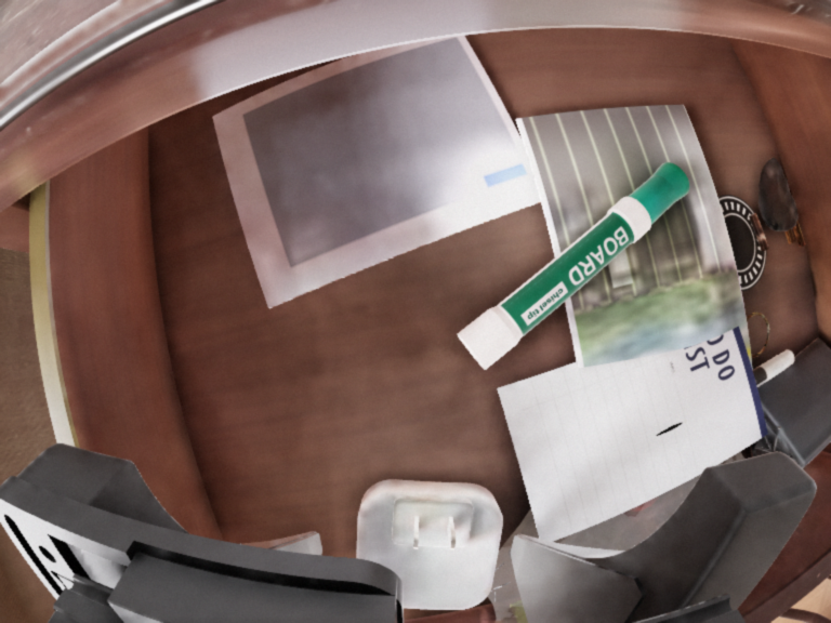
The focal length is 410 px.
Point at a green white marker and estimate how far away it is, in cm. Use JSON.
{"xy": [624, 230], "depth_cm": 14.8}
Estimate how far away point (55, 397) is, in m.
0.096
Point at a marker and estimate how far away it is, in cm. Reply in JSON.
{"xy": [787, 356], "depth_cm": 15.6}
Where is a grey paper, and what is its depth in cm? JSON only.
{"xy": [449, 147], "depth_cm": 16.7}
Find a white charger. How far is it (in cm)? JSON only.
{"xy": [422, 516], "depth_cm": 14.5}
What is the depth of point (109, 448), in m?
0.112
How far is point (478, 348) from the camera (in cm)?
14.8
